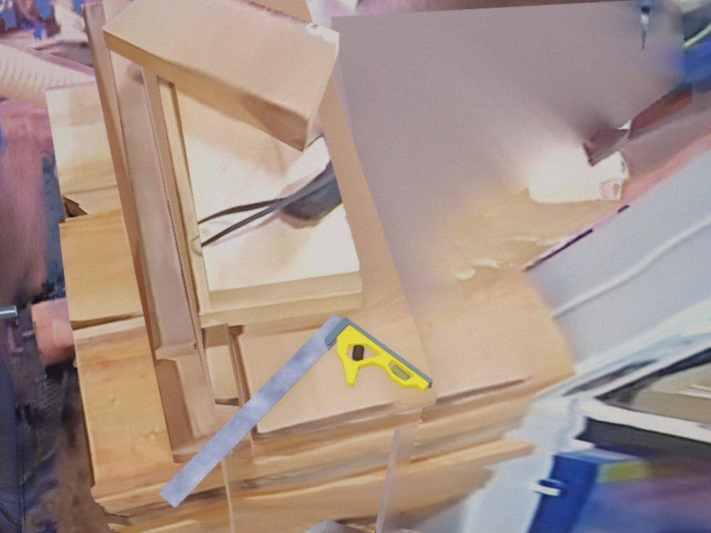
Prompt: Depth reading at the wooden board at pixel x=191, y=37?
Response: Estimated at 1228 mm.

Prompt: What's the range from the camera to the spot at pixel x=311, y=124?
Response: Around 1191 mm.

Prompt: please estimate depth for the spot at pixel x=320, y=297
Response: 1108 mm, roughly.

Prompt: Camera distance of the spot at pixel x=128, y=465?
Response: Looks like 1110 mm.

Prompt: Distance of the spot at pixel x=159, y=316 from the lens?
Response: Looks like 1157 mm.

